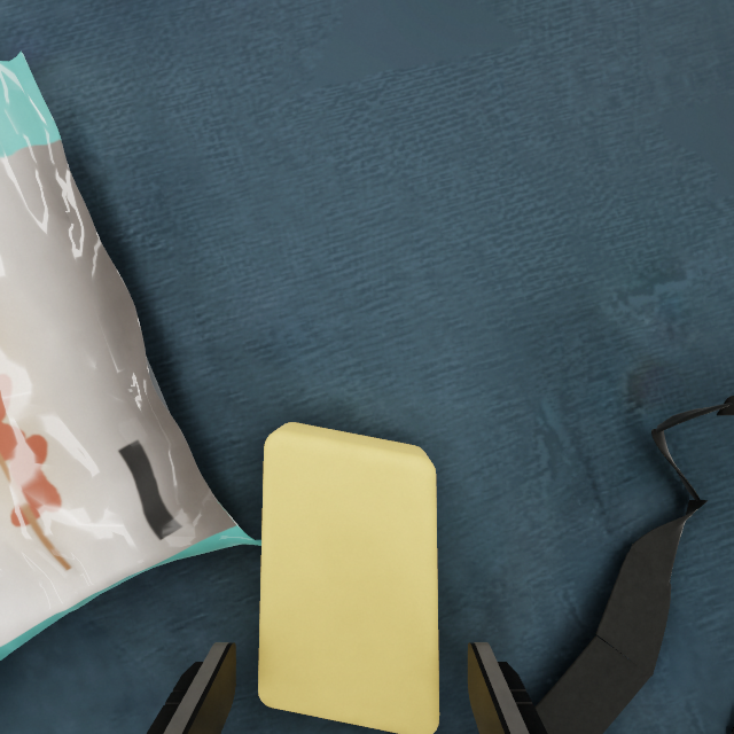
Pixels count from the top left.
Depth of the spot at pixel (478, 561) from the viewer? The camera is separated from the spot at pixel (478, 561) by 15.4 cm.
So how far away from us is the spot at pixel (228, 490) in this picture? From the viewpoint of this photo, the spot at pixel (228, 490) is 15.3 cm away.
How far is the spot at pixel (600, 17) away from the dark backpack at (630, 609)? The distance from the spot at pixel (600, 17) to the dark backpack at (630, 609) is 26.0 cm.
